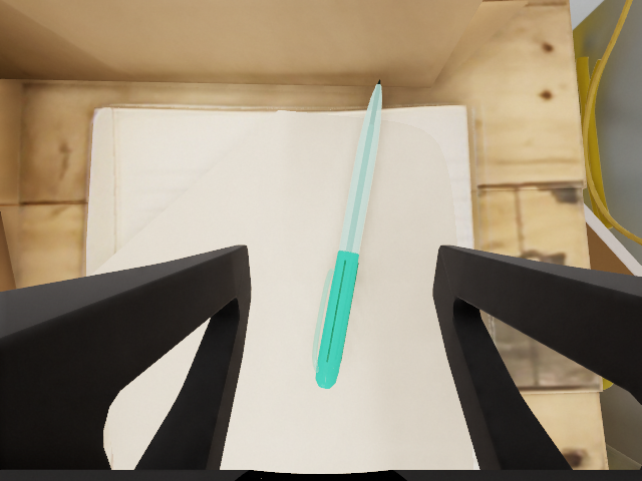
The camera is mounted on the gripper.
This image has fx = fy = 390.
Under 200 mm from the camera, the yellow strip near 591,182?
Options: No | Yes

No

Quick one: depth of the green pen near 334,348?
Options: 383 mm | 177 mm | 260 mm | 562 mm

177 mm

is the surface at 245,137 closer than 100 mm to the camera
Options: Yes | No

No

